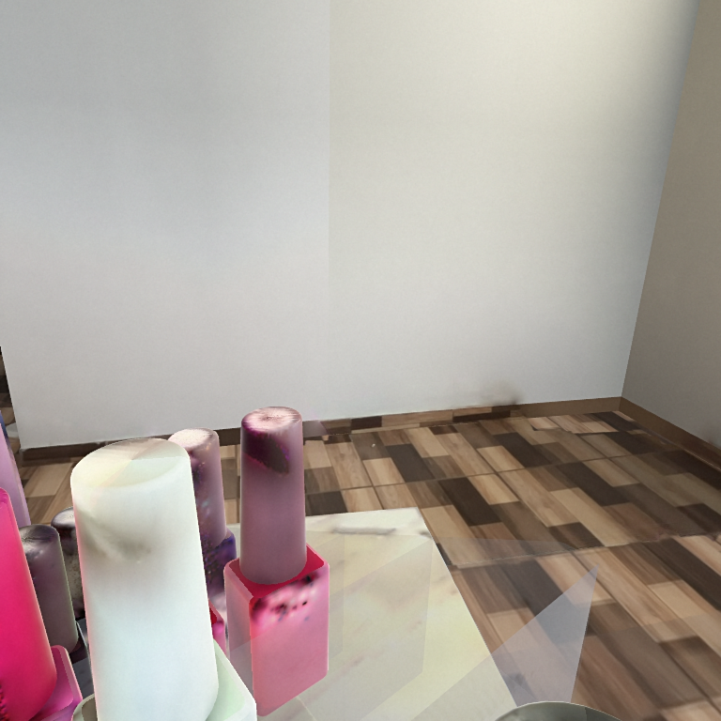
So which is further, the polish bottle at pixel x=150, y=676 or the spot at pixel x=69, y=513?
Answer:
The farther one is the spot at pixel x=69, y=513.
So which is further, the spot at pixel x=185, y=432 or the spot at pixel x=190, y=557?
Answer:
The farther one is the spot at pixel x=185, y=432.
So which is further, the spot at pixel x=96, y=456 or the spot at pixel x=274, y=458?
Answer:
The farther one is the spot at pixel x=274, y=458.
